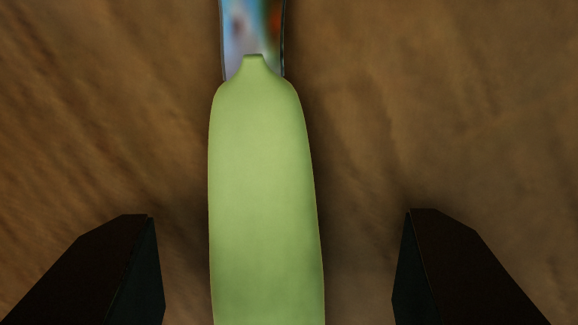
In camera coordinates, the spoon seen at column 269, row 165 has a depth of 0.09 m.
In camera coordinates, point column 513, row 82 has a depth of 0.10 m.
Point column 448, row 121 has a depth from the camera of 0.10 m.
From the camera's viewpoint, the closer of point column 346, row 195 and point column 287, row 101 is point column 287, row 101.
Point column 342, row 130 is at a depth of 0.10 m.
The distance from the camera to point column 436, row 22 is 0.09 m.
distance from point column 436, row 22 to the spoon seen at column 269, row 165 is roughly 0.03 m
